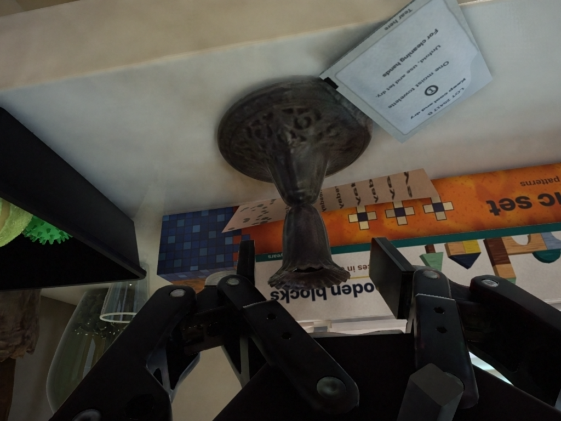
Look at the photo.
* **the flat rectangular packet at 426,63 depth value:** 16.0 centimetres.
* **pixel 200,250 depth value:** 27.4 centimetres.
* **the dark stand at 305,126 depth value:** 18.6 centimetres.
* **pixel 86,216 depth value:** 22.5 centimetres.
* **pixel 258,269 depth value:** 25.0 centimetres.
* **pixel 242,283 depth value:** 12.0 centimetres.
